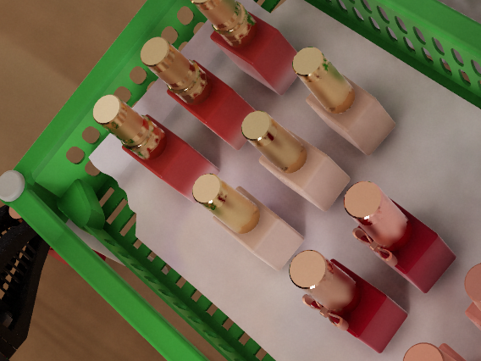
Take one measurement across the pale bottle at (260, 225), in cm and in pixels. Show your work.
Physical span ≈ 2.1 cm
Edges: (244, 246), (272, 211)
Apparent span = √((272 - 244)² + (246 - 211)²) = 45 px
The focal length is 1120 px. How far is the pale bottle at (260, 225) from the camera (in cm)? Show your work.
Distance from the camera = focal length × physical span / apparent span = 1120 × 2.1 / 45 = 52.3 cm
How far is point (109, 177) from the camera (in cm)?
60.3
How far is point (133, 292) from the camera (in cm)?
53.6
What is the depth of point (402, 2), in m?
0.505
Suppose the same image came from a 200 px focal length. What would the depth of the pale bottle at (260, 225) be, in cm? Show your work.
Distance from the camera = focal length × physical span / apparent span = 200 × 2.1 / 45 = 9.3 cm
